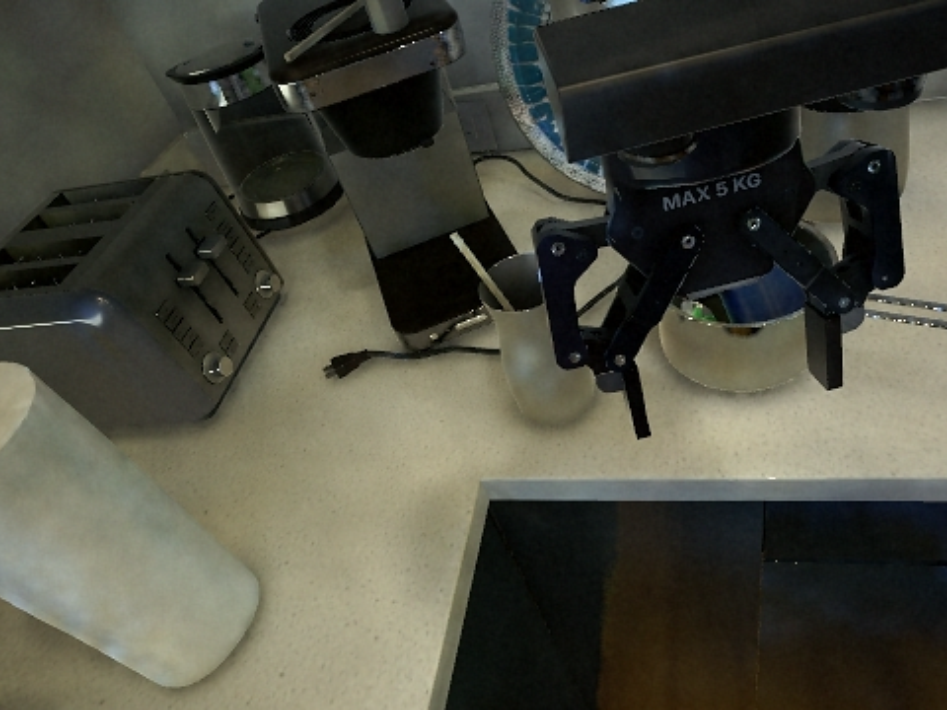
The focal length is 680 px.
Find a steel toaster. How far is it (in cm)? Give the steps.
Location: (190, 290)
Endpoints: (29, 212), (220, 403)
Apparent span = √((220 - 29)² + (403 - 212)²) = 270 px
Actual span ≈ 33.2 cm
Distance = focal length × actual span / apparent span = 680 × 33.2 / 270 = 83.6 cm
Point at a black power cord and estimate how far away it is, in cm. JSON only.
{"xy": [342, 365], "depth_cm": 78.9}
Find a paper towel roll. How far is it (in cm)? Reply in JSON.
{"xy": [56, 486], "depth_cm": 42.4}
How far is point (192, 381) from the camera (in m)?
0.750
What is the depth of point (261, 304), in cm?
87.8
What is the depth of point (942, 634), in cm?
80.8
